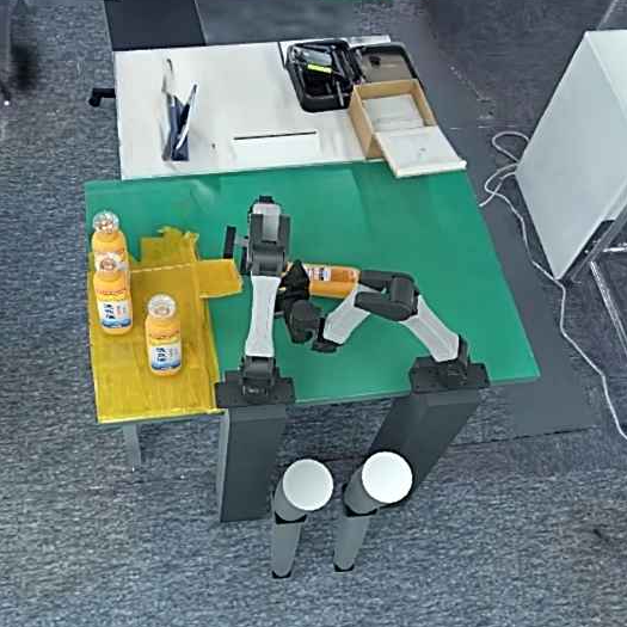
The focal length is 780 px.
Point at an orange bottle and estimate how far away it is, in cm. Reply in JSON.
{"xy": [161, 333], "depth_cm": 186.1}
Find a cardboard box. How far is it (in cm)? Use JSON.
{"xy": [418, 147], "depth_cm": 233.0}
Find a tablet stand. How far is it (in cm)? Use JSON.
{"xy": [180, 154], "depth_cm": 244.3}
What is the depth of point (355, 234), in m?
2.321
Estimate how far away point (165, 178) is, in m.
2.378
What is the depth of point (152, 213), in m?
2.314
